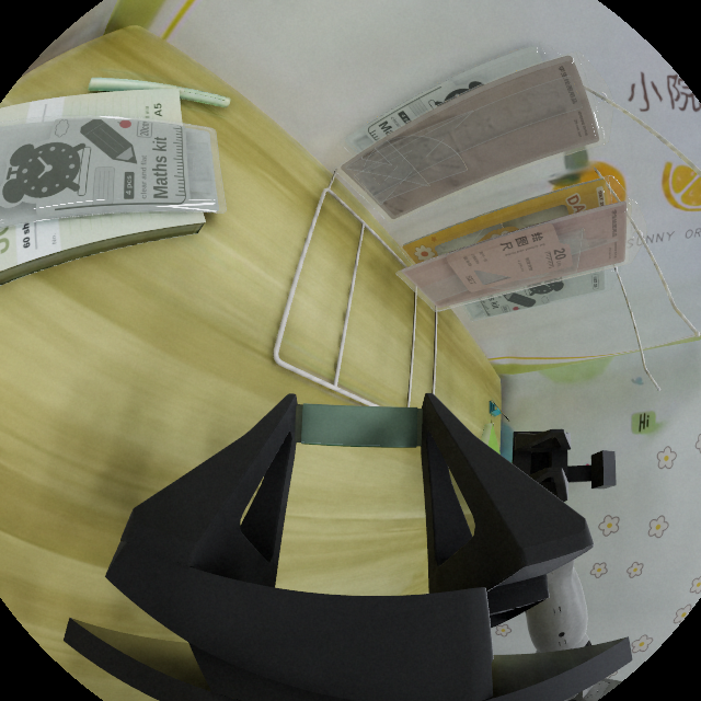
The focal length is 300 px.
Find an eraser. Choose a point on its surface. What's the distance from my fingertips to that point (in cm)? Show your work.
Where the fingertips would meet: pixel (359, 405), depth ≈ 11.4 cm
Eraser: pixel (348, 421), depth ≈ 11.0 cm
Forward = object depth − fingertip depth = 11.0 − 11.4 = -0.4 cm
Right of the fingertips ≈ -0.4 cm
Down from the fingertips ≈ 0.5 cm
Total distance = √(forward² + right² + down²) = √((-0.4)² + (-0.4)² + 0.5²) = 0.8 cm
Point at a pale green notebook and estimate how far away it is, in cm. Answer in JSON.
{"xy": [43, 250], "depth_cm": 8.7}
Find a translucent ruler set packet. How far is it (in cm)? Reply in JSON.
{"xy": [400, 176], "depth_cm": 22.4}
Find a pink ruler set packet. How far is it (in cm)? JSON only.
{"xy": [438, 283], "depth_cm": 27.1}
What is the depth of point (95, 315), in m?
0.123
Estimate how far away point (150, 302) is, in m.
0.151
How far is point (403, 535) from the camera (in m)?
0.302
